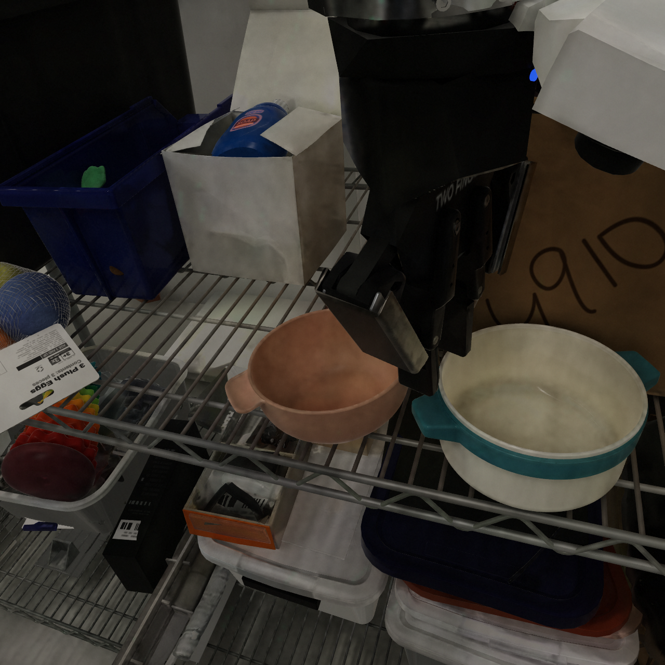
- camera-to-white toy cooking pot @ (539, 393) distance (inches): 16
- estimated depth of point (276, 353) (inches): 17
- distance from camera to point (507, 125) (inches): 7
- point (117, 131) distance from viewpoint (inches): 25
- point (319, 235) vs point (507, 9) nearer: point (507, 9)
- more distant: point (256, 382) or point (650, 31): point (256, 382)
